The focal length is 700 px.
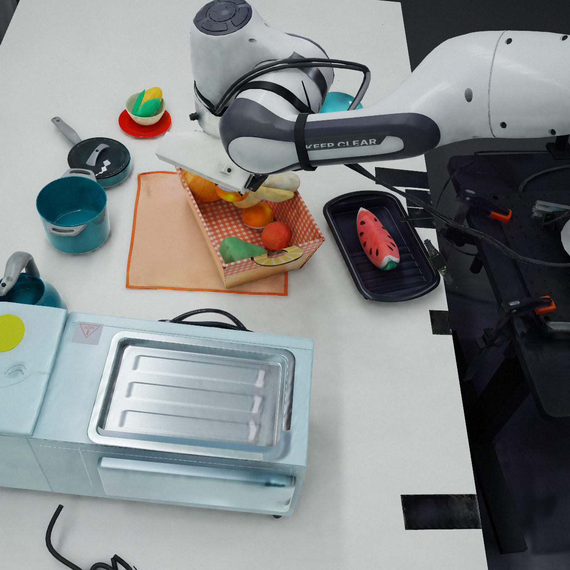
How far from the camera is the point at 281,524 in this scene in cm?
96.3

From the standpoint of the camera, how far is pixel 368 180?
1.380 metres

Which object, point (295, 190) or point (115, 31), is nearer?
point (295, 190)

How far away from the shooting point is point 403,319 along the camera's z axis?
1.188m

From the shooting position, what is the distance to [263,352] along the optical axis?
2.893 ft

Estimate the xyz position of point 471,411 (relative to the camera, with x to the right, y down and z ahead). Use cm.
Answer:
(49.1, 33.3, 183.3)

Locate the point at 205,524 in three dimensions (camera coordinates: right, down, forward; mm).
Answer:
(-108, 326, 953)

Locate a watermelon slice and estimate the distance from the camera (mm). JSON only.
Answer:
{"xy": [387, 250], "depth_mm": 1196}

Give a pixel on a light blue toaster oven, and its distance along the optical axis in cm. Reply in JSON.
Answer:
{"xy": [26, 440], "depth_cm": 79.6}

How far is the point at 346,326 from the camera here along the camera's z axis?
3.834 ft

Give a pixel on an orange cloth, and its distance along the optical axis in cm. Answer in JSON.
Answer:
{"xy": [155, 234], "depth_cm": 124.3}

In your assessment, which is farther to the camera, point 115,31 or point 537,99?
point 115,31

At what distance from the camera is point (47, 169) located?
1314mm

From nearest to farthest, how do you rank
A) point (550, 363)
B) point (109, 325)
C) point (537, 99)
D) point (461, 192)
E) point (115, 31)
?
point (537, 99) < point (109, 325) < point (550, 363) < point (461, 192) < point (115, 31)

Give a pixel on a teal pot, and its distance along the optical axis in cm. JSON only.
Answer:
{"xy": [81, 217], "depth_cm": 125.0}

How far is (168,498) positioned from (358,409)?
0.336m

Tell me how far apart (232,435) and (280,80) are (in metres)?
0.416

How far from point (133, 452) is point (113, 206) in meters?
0.598

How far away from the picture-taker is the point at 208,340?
88.4 centimetres

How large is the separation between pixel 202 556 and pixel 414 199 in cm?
54.3

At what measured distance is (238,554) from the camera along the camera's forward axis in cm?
93.4
